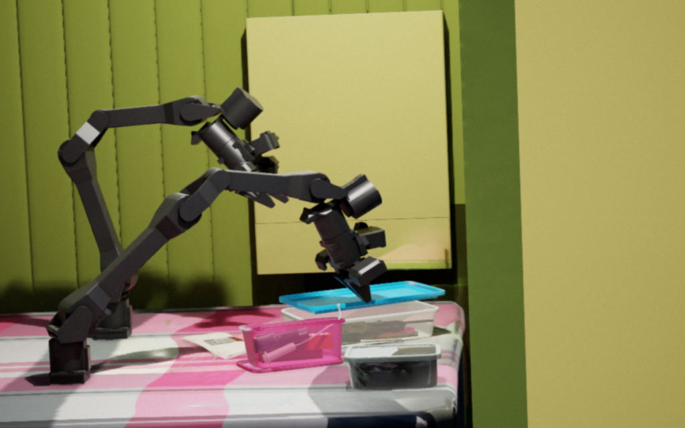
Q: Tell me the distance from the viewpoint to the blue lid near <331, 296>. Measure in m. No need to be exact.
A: Measured from the camera, the blue lid near <331, 296> is 4.0 metres away.
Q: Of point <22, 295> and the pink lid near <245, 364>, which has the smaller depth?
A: Between point <22, 295> and the pink lid near <245, 364>, the one more in the foreground is the pink lid near <245, 364>.
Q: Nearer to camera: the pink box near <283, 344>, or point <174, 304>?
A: Measured from the camera, the closer of the pink box near <283, 344> and point <174, 304> is the pink box near <283, 344>.
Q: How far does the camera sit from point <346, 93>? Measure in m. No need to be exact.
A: The z-distance from the camera to point <346, 93> is 4.3 metres.
